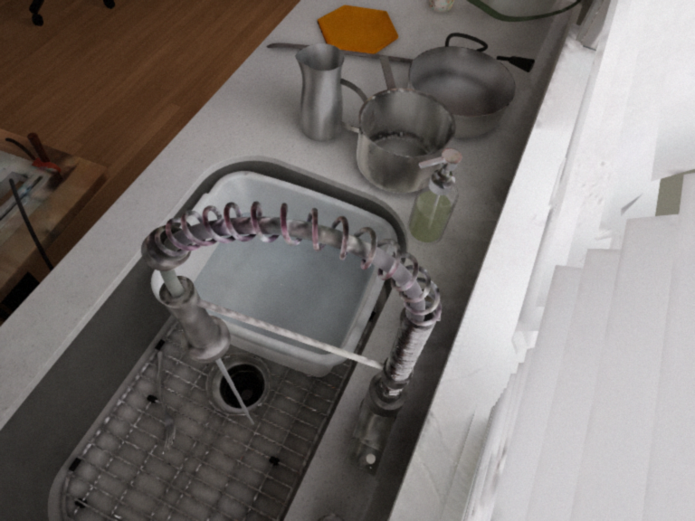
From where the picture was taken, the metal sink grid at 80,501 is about 78.3cm away.
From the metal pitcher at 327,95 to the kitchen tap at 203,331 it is 52.9cm.
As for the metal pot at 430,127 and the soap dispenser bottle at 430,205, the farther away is the metal pot.
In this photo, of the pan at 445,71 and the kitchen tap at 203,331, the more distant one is the pan.
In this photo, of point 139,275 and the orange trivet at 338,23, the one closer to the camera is point 139,275.
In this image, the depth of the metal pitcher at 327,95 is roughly 85.3cm.
